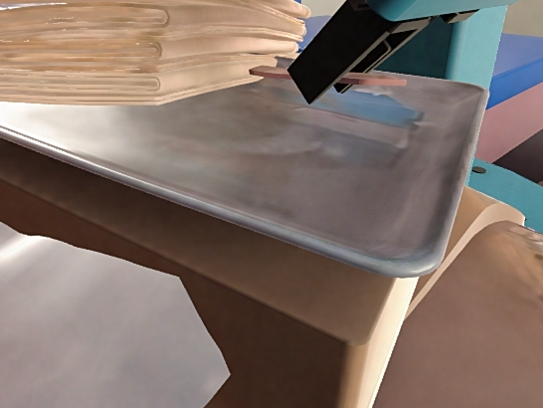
From the camera's point of view, is the point at [61, 134] or the point at [280, 294] farther away?
The point at [61, 134] is farther.

From the camera's point of view, is the point at [366, 11] or the point at [285, 139] farther away?
The point at [285, 139] is farther.

From the camera's point of view, is the point at [277, 296] or the point at [134, 145] farther away?
The point at [134, 145] is farther.

camera to the point at [150, 244] distance pls
The depth is 17.2cm.

Compute the norm of the vector from the point at [150, 244] to the point at [285, 139].
Estimated: 9.7cm.

What is the Euclidean distance between the point at [277, 296] and the point at [366, 11]?
Roughly 12.3cm.

